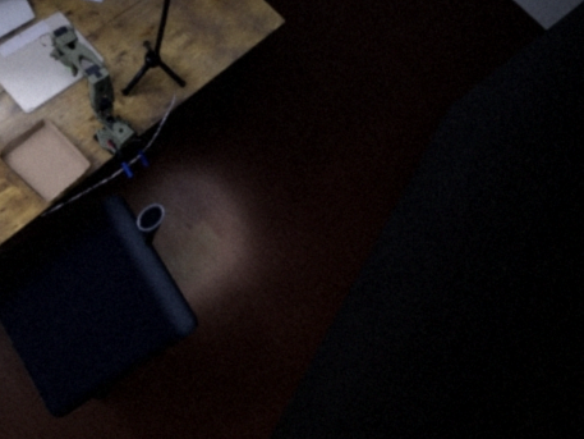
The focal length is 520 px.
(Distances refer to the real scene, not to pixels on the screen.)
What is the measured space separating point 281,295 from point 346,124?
0.84m

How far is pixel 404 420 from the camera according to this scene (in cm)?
123.3

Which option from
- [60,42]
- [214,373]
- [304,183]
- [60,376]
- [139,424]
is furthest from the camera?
[304,183]

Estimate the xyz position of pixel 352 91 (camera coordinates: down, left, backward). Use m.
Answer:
(-0.595, -0.271, -2.454)

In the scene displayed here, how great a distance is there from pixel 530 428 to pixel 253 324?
123.2 centimetres

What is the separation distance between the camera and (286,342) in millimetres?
2040

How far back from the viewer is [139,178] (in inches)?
79.69

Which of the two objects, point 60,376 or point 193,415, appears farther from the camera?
point 193,415

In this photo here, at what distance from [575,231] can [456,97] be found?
1.63m

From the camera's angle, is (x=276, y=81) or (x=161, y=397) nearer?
(x=161, y=397)

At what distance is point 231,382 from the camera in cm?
193.4

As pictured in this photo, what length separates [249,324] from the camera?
79.22 inches

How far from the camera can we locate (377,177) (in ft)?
7.77

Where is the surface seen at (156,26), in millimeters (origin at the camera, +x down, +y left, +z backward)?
(-605, 424, -1558)

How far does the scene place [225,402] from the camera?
1.91 meters

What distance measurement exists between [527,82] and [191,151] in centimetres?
124.9

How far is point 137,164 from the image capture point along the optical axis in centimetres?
203.6
